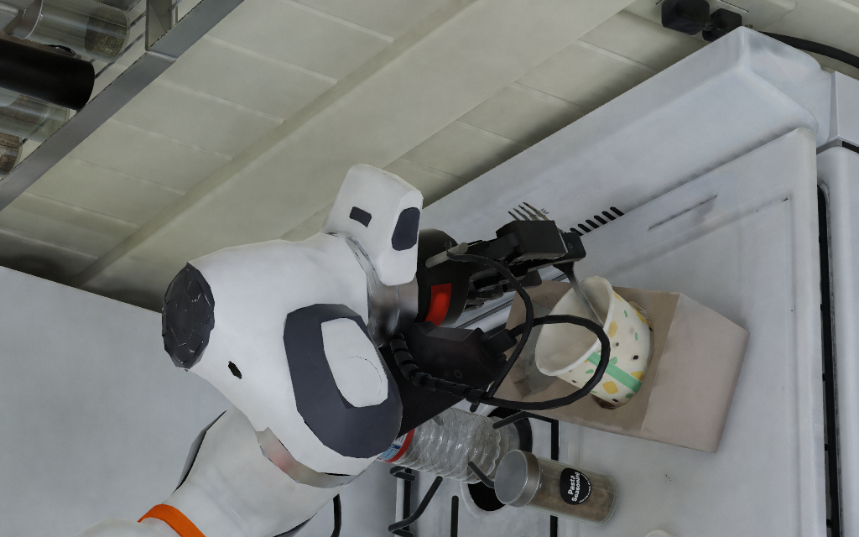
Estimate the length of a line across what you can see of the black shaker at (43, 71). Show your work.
Actual size: about 3.9 cm
Endpoints: (36, 98), (49, 51)
Apparent size = sqrt((49 - 36)^2 + (98 - 51)^2) = 49 px
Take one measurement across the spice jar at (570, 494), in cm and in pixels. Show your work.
Actual size: about 4.3 cm
Endpoints: (565, 518), (578, 466)
Apparent size = sqrt((578 - 565)^2 + (518 - 466)^2) = 54 px
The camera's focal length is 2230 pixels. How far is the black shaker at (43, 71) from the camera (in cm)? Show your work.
Depth = focal length * actual size / apparent size = 2230 * 3.9 / 49 = 177.5 cm
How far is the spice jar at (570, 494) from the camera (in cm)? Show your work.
Depth = focal length * actual size / apparent size = 2230 * 4.3 / 54 = 177.6 cm
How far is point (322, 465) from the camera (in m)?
1.481
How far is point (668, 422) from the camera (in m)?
1.682
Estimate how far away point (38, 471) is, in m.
1.984
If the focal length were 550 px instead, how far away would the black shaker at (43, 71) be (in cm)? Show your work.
Depth = focal length * actual size / apparent size = 550 * 3.9 / 49 = 43.8 cm
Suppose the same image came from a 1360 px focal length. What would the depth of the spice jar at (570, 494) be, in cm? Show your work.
Depth = focal length * actual size / apparent size = 1360 * 4.3 / 54 = 108.3 cm
